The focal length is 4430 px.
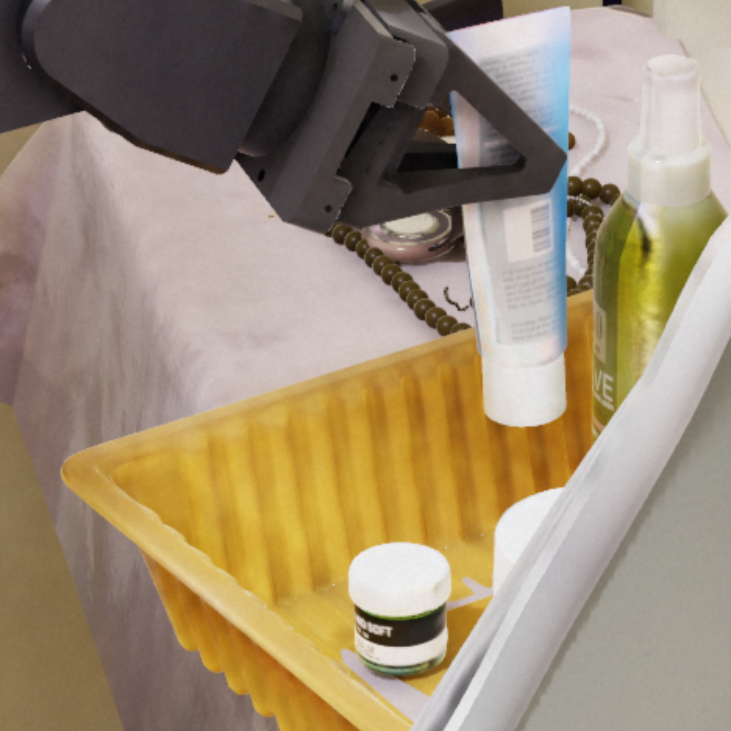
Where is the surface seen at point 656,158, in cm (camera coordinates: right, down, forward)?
(9.2, -6.5, 140.1)

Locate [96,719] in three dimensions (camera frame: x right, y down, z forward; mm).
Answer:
(-135, 177, 2211)

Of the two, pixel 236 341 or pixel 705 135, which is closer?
pixel 236 341

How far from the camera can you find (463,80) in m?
1.358

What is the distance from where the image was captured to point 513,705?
3.541ft

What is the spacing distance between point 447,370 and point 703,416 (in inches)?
16.84

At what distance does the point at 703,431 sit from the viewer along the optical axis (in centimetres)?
106.0

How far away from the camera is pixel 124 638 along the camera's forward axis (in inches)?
66.48

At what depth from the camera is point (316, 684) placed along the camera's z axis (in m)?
1.303

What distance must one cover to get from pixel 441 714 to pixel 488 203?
1.074 ft

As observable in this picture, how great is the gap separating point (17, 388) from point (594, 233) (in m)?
0.327

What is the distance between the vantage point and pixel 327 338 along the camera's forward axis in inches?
64.21

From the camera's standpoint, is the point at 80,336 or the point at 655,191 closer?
the point at 655,191

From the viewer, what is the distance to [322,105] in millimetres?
1331

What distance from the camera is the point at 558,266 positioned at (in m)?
1.421

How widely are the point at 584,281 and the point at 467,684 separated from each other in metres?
0.563

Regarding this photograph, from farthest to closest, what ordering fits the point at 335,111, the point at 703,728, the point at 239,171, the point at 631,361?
the point at 239,171, the point at 631,361, the point at 335,111, the point at 703,728
